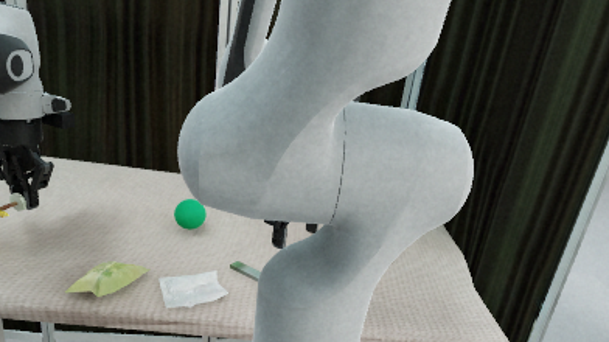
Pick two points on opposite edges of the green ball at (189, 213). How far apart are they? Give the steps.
Physical size: about 6.1 cm
Endpoints: (179, 203), (201, 225)
Size in the image = sqrt((201 - 179)^2 + (225 - 203)^2) = 31 px
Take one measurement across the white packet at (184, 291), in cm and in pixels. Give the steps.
Physical size: about 9.5 cm
Endpoints: (163, 294), (222, 286)
Size in the image = sqrt((222 - 163)^2 + (294 - 286)^2) = 60 px
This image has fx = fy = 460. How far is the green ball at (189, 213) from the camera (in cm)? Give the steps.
Depth = focal length * physical size / size in the image = 460 * 6.1 / 31 = 90.5 cm
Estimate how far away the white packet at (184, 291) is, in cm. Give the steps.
Depth = focal length * physical size / size in the image = 460 * 9.5 / 60 = 72.8 cm
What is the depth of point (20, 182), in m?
0.860
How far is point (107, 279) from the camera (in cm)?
73.3
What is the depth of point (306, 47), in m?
0.294
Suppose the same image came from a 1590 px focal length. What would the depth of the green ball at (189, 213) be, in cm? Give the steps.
Depth = focal length * physical size / size in the image = 1590 * 6.1 / 31 = 312.9 cm
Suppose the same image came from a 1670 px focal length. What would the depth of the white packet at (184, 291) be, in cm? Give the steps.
Depth = focal length * physical size / size in the image = 1670 * 9.5 / 60 = 264.4 cm
